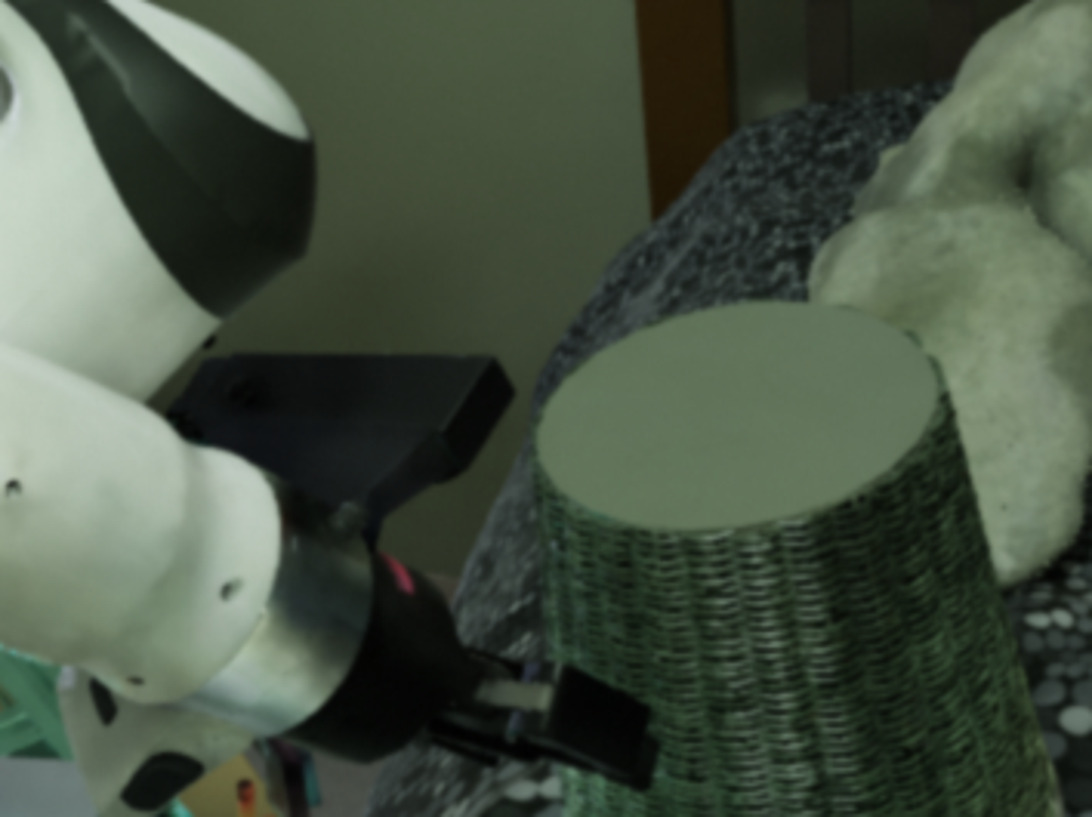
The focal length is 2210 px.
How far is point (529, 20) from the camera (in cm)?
205.3
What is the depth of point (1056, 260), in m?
1.45
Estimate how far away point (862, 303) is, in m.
1.45
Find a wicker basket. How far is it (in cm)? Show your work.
Location: (630, 457)
Edge pixels: (546, 628), (998, 592)
Size in pixels = √((998 - 546)² + (628 - 592)²) = 453 px
Actual size ≈ 21.4 cm
Depth = focal length × actual size / size in pixels = 2210 × 21.4 / 453 = 104.4 cm
